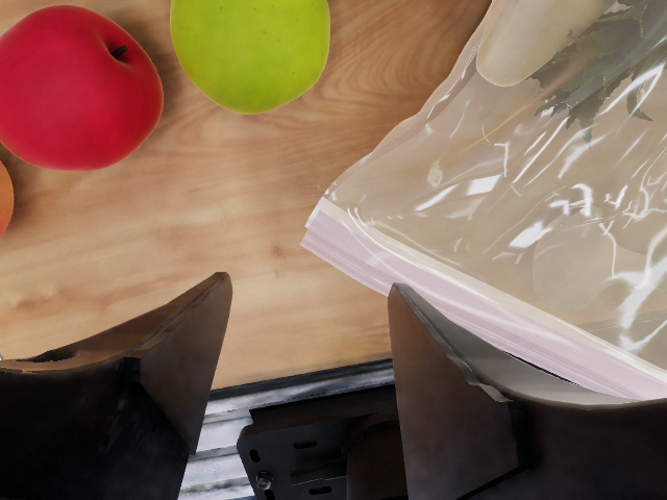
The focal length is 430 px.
What's the depth to the red fruit at <64, 106>? Measure in cm. -> approximately 17.2 cm
Compute the depth of the spot at <139, 6> in camera coordinates. Measure in cm. -> approximately 21.7 cm
Where along the depth axis is the spot at <368, 85>, counting from the camera? Measure in cm. -> approximately 22.6 cm
